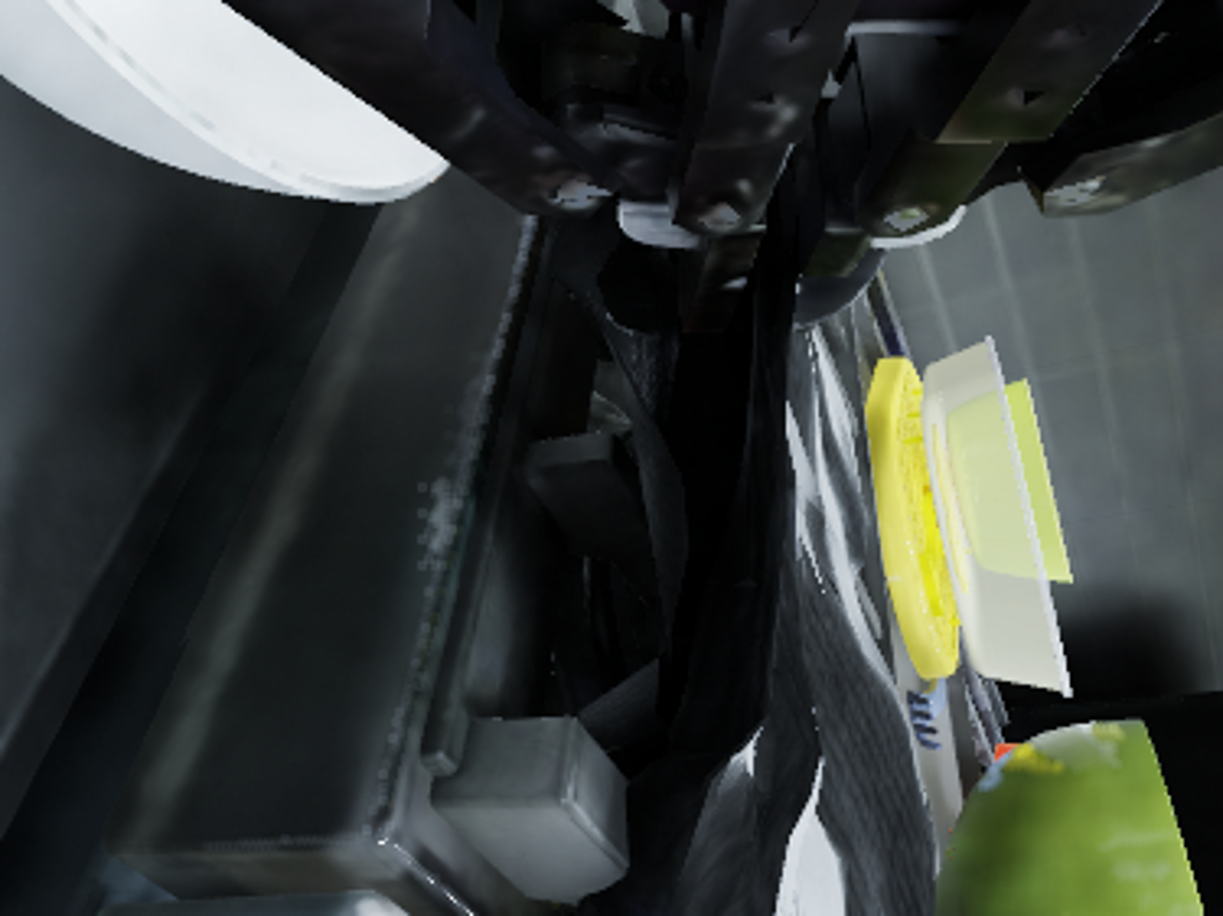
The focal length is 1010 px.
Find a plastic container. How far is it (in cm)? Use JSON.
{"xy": [970, 500], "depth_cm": 46.9}
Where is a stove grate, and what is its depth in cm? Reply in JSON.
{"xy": [536, 519], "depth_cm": 19.3}
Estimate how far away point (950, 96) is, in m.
0.098
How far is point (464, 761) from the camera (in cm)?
15.1
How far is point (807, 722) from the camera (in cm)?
16.8
